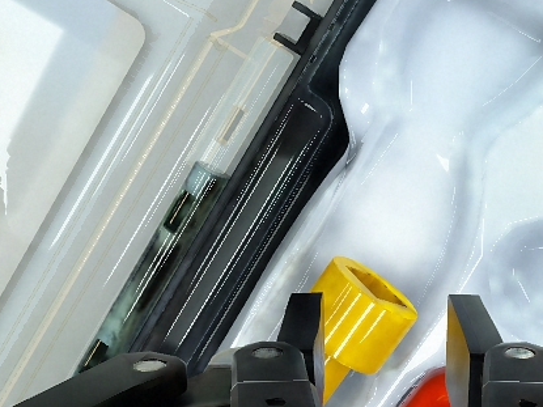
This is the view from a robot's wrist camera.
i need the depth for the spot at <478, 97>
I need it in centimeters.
24.6 cm

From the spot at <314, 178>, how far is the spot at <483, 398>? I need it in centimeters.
16.7 cm

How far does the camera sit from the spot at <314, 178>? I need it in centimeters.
27.8 cm

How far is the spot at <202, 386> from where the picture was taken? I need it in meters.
0.146 m

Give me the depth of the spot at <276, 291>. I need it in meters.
0.249 m

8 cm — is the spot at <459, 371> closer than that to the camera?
no

